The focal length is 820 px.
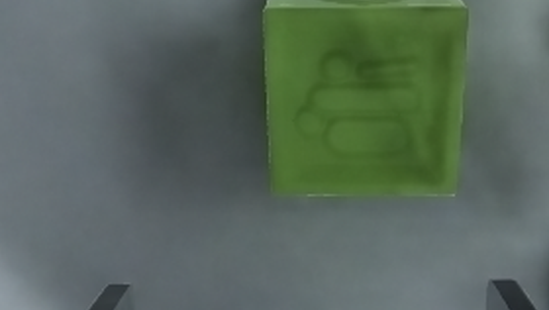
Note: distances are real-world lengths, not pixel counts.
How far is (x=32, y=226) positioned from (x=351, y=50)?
0.490ft

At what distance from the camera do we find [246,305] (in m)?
0.32

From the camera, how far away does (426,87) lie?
22.6 centimetres

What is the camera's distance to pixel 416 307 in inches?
12.27

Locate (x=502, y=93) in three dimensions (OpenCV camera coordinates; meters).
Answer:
(0.078, -0.021, 0.280)

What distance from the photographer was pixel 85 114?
0.956 feet

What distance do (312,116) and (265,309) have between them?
0.366 feet

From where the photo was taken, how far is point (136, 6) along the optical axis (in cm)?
27.7

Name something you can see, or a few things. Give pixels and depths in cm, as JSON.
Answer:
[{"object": "lime green block", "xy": [351, 116], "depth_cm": 23.0}]

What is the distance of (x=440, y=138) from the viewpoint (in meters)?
0.23

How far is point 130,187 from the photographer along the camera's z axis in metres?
0.30

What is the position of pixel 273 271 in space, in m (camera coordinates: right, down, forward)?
(0.000, 0.044, 0.309)

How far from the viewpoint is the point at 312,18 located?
220mm
